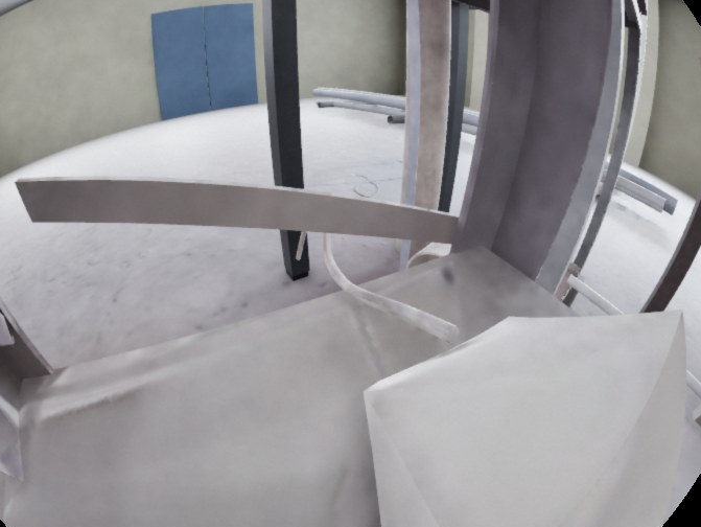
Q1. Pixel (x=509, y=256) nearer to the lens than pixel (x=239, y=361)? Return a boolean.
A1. False

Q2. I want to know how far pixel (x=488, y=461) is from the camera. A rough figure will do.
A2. 4 centimeters

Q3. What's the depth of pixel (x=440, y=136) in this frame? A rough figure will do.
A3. 71 centimeters

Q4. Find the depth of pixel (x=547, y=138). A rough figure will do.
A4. 13 centimeters

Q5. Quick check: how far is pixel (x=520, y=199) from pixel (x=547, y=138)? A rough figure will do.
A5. 5 centimeters

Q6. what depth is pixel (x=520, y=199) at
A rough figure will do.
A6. 17 centimeters

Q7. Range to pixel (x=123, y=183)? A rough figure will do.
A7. 9 centimeters

